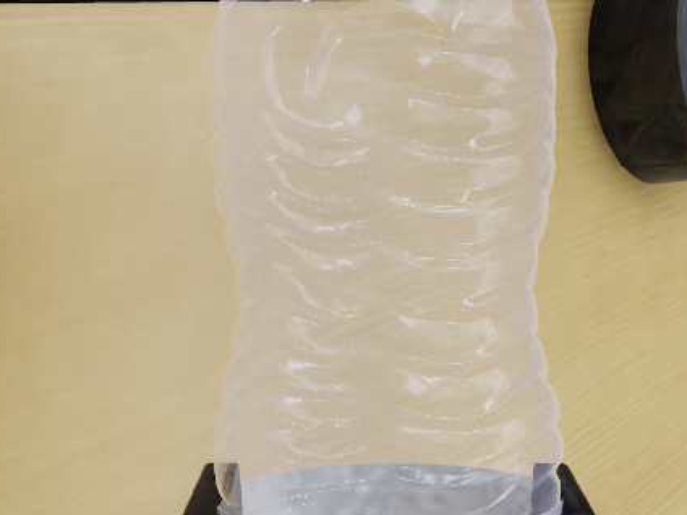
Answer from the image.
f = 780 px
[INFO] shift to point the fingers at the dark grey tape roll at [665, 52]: right: 14cm, up: 10cm
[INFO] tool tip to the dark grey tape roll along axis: 24cm
